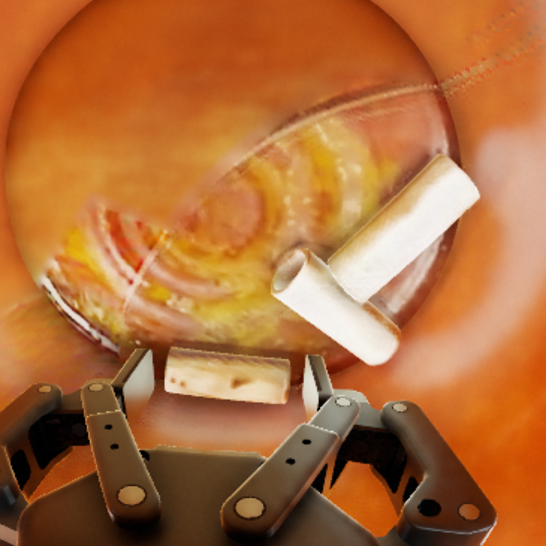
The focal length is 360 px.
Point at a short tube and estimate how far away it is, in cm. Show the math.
Pixel: (220, 373)
Endpoints: (165, 369), (289, 382)
Size in the image = √((289 - 165)² + (382 - 369)²) = 125 px
Actual size ≈ 5.7 cm
Distance from the camera = focal length × actual size / size in the image = 360 × 5.7 / 125 = 16.4 cm
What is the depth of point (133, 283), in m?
0.15
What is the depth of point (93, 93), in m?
0.11
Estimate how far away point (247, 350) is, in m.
0.17
